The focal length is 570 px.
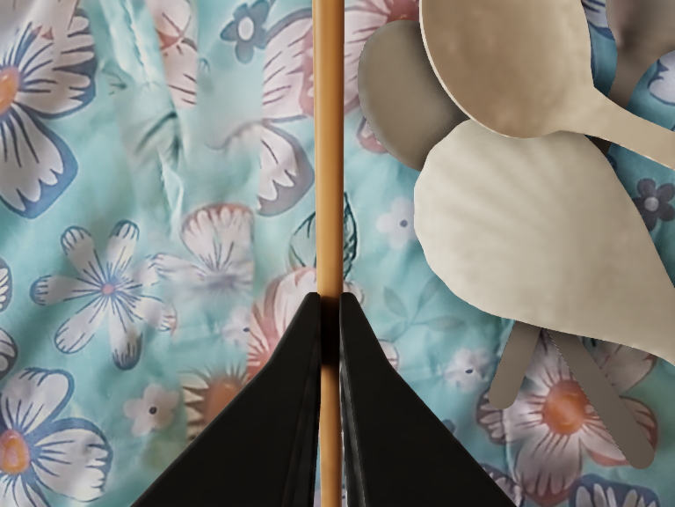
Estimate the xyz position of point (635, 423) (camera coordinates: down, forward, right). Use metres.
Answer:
(0.062, 0.209, 0.109)

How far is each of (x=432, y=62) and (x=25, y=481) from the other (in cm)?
21.5

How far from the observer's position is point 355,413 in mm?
84

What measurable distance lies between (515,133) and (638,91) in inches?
2.00

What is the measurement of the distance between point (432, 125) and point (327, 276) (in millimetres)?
94

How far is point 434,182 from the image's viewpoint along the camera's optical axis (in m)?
0.19

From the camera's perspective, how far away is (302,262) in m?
0.21

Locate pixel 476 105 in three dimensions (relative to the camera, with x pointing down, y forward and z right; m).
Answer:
(-0.047, 0.181, 0.044)

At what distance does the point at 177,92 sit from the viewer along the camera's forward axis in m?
0.20

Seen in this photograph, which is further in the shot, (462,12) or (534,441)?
(534,441)

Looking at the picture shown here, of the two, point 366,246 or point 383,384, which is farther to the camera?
point 366,246

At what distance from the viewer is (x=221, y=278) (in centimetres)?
21.4

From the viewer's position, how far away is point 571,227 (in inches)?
7.40

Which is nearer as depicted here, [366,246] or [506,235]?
[506,235]

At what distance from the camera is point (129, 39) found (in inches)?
7.77

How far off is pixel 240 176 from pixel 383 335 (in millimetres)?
80

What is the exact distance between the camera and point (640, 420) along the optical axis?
21.9 centimetres

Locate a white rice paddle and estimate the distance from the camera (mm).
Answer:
[560, 272], 189 mm
